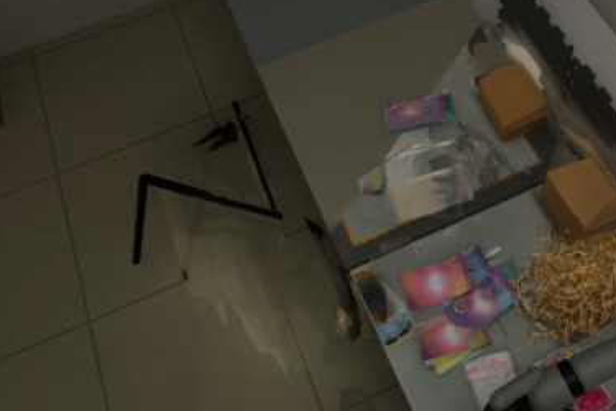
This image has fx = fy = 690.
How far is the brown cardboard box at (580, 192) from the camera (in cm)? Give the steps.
True size ≈ 15.8 cm
Edges: (564, 166), (604, 230)
Apparent size = √((604 − 564)² + (230 − 166)²) = 75 px
Depth = focal length × true size ÷ apparent size = 690 × 15.8 ÷ 75 = 145.4 cm
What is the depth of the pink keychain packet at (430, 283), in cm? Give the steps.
True size ≈ 14.7 cm
Edges: (404, 292), (467, 271)
Apparent size = √((467 − 404)² + (292 − 271)²) = 66 px
Depth = focal length × true size ÷ apparent size = 690 × 14.7 ÷ 66 = 153.7 cm
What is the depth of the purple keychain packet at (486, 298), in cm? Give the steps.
True size ≈ 14.9 cm
Edges: (455, 324), (508, 281)
Apparent size = √((508 − 455)² + (324 − 281)²) = 68 px
Depth = focal length × true size ÷ apparent size = 690 × 14.9 ÷ 68 = 151.2 cm
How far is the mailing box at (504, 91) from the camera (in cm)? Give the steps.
True size ≈ 17.3 cm
Edges: (491, 70), (528, 129)
Apparent size = √((528 − 491)² + (129 − 70)²) = 70 px
Depth = focal length × true size ÷ apparent size = 690 × 17.3 ÷ 70 = 170.5 cm
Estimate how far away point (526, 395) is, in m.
1.160
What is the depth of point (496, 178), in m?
1.646
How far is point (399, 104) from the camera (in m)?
1.761
